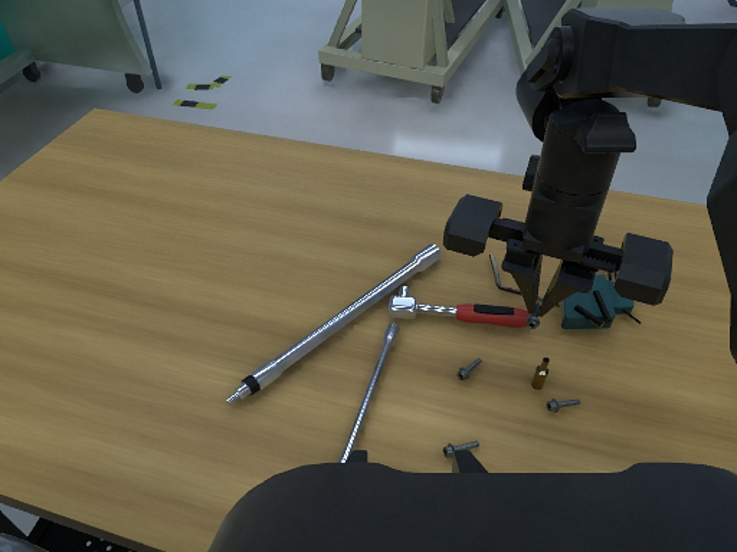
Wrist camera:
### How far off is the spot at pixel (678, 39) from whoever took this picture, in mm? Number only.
273

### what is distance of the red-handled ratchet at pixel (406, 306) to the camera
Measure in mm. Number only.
607

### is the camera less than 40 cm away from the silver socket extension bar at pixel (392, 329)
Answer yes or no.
No

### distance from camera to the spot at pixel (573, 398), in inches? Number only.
21.5

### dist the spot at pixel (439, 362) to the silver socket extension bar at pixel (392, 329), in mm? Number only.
59

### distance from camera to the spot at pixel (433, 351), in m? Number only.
0.586

